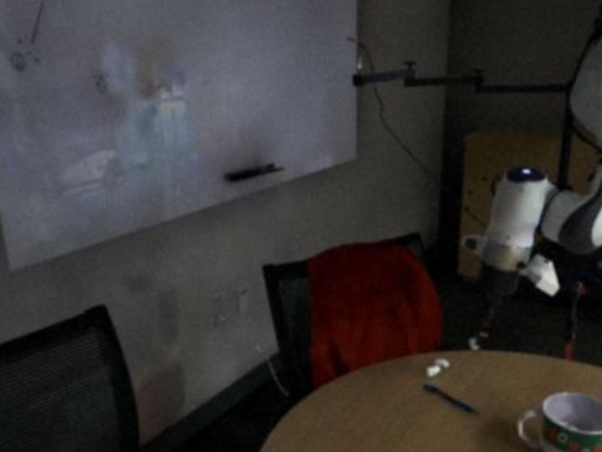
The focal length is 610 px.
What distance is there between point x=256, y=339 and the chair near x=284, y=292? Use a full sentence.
The Euclidean distance from point x=256, y=339 to the chair near x=284, y=292 measures 1.27 meters.

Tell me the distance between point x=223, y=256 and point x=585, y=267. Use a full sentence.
The distance of point x=223, y=256 from point x=585, y=267 is about 1.27 meters.

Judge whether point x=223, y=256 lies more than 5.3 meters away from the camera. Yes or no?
no

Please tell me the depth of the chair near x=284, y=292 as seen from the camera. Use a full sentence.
In this image, the depth of the chair near x=284, y=292 is roughly 1.36 meters.

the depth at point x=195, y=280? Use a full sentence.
The camera is separated from point x=195, y=280 by 2.21 meters.

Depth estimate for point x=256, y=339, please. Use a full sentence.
Relative to the camera, point x=256, y=339 sits at a depth of 2.57 meters.

